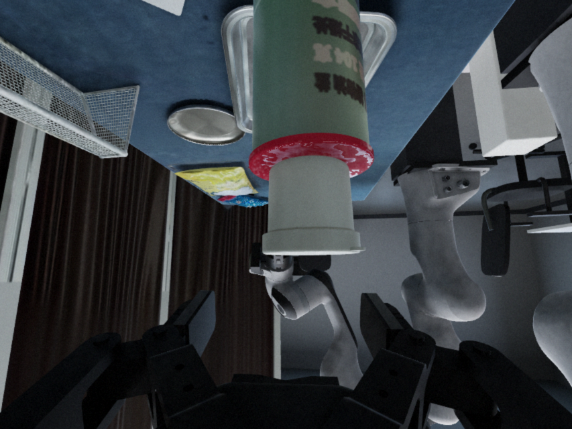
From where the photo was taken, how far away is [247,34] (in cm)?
30.4

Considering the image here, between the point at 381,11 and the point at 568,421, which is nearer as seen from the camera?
the point at 568,421

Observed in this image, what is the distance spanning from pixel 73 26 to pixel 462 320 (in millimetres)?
840

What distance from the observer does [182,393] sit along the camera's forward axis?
65 mm

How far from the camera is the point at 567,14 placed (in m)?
0.297

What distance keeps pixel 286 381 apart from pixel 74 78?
0.473 m

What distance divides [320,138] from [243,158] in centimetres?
56.4

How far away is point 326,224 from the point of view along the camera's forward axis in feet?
0.429

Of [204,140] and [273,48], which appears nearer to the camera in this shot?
[273,48]

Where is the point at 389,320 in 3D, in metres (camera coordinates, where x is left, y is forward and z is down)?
(-0.042, 0.112, 0.043)

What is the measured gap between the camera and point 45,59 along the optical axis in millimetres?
332

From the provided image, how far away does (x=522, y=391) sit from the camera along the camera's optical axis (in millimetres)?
75

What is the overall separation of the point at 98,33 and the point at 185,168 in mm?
440

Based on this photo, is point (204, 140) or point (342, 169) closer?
point (342, 169)

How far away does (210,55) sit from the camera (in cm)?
33.5

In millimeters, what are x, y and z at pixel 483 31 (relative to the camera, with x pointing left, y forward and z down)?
(-222, 314, -206)

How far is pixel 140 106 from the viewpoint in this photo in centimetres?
43.7
